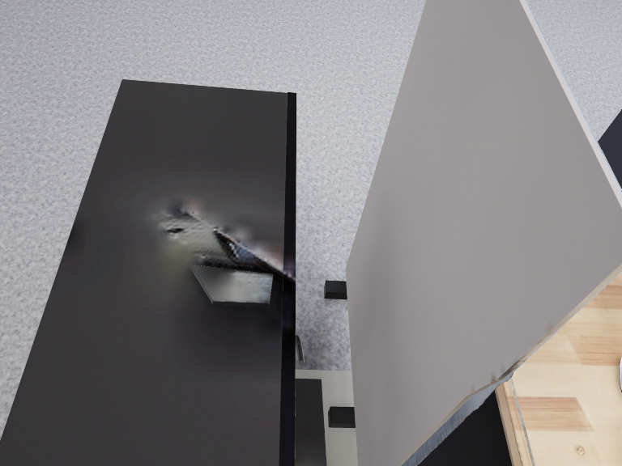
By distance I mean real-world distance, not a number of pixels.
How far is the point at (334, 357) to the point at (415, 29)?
1.23 metres

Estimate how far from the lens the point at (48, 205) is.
1.13 metres

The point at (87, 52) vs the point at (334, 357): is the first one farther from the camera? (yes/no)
yes

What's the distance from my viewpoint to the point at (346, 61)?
1.58 metres

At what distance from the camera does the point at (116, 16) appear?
1.59 metres

